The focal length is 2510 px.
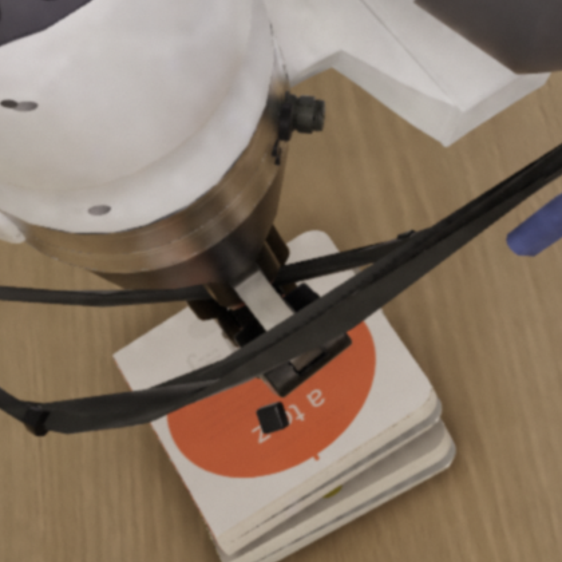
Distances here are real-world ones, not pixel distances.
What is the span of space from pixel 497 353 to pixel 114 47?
0.400 m

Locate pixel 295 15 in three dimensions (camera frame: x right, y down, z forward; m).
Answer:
(0.004, -0.070, 0.665)

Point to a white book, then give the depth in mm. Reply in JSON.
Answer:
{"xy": [317, 523], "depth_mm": 856}

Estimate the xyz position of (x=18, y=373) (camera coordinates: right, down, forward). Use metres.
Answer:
(-0.101, 0.036, 0.966)

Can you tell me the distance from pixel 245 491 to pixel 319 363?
5.40 inches

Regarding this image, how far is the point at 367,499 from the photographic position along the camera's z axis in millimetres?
857

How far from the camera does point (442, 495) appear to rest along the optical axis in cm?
85.5

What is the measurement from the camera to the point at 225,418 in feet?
2.875

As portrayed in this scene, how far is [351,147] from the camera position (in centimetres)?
97.3

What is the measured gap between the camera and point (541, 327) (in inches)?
34.81

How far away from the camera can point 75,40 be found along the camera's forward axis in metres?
0.498

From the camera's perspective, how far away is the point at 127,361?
910mm

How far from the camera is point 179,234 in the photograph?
628 mm
